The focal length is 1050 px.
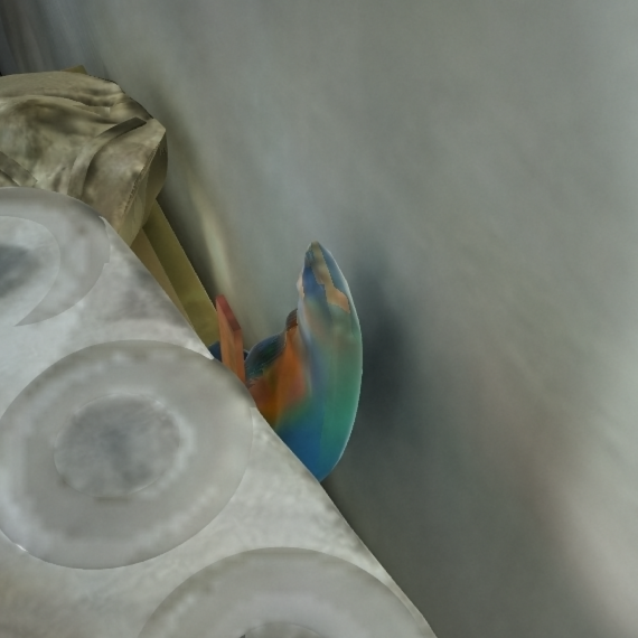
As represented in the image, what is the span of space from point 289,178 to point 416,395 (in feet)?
0.50

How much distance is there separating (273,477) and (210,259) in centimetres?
50.7

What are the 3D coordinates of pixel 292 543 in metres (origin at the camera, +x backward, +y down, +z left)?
(-0.331, 0.071, 0.008)

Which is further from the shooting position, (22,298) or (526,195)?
(22,298)

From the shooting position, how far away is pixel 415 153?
42.4 centimetres

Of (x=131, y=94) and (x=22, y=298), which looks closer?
(x=22, y=298)

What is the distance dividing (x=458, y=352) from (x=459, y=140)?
0.10 metres

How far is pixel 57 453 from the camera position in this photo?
35.3 cm

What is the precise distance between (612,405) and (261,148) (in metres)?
0.33

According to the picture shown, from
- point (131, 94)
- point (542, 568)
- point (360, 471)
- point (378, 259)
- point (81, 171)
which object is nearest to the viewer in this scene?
point (542, 568)

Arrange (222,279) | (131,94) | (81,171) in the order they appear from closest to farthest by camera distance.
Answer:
(81,171), (222,279), (131,94)

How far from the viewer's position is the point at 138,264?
1.365 feet

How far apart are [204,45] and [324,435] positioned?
29.2cm

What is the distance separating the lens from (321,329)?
462mm

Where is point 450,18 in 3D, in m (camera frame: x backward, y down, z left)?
(-0.365, -0.104, -0.045)

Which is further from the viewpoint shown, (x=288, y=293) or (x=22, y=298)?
(x=288, y=293)

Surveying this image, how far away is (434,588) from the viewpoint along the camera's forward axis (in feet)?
1.89

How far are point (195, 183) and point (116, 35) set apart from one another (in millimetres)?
191

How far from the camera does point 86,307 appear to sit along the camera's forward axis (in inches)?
15.68

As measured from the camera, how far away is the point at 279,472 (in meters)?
0.35

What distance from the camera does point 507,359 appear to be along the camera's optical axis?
1.331 ft

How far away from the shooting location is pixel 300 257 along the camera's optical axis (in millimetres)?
614

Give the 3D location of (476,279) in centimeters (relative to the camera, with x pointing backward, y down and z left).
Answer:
(-40.9, -1.5, -6.1)
